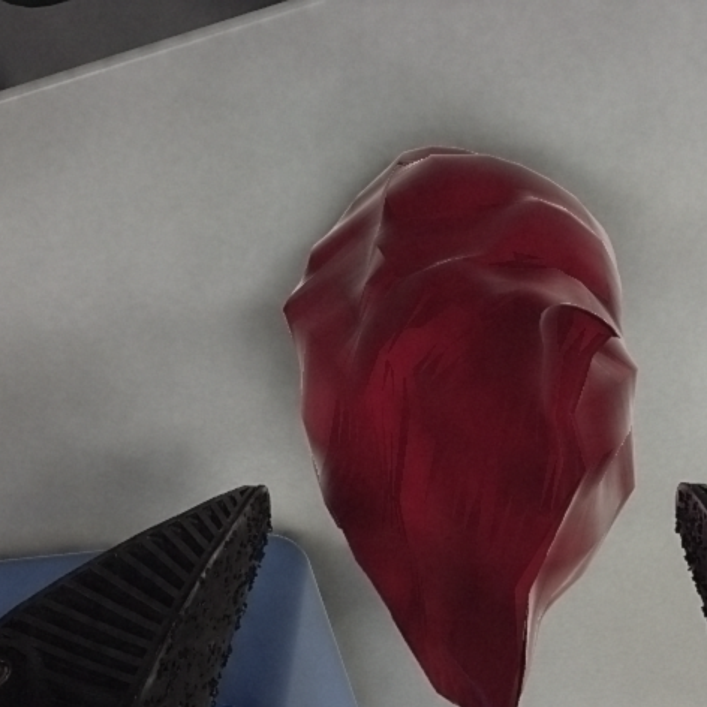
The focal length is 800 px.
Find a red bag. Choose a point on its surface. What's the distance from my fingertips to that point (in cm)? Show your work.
Where the fingertips would meet: at (472, 446), depth ≈ 17.8 cm
Red bag: at (427, 316), depth ≈ 13.8 cm
Ahead = object depth - fingertip depth = 13.8 - 17.8 = -4.0 cm
Right of the fingertips ≈ -0.8 cm
Down from the fingertips ≈ -2.7 cm
Straight-line distance = √(ahead² + right² + down²) = √((-4.0)² + (-0.8)² + (-2.7)²) = 4.9 cm
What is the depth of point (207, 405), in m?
0.23
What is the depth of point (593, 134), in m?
0.19
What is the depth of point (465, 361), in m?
0.13
